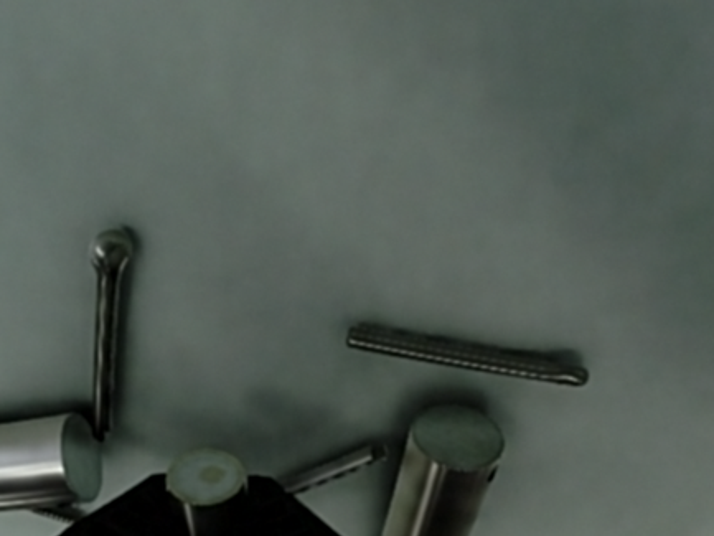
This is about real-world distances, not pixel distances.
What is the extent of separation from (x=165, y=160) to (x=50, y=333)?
0.151 feet

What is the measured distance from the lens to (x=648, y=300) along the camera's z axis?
0.128 m

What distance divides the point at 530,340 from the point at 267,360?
5.3cm

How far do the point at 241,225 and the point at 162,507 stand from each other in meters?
0.051

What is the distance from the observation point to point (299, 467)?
5.69 inches

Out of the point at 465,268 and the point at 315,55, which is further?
the point at 465,268

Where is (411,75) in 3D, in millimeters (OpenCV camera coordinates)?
(9, -30, 98)

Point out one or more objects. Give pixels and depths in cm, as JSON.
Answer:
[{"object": "cotter pin", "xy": [104, 380], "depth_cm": 12.0}]

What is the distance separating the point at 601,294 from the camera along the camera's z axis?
0.412 ft

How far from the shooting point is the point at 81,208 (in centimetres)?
10.5

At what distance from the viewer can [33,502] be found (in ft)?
0.384

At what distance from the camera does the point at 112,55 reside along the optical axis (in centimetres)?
9.1

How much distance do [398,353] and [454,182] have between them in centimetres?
3.4

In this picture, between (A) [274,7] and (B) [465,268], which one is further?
(B) [465,268]

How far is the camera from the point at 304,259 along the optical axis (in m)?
0.114

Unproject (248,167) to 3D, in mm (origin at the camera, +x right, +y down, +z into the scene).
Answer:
(-18, -16, 104)

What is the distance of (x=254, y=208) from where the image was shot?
108 millimetres
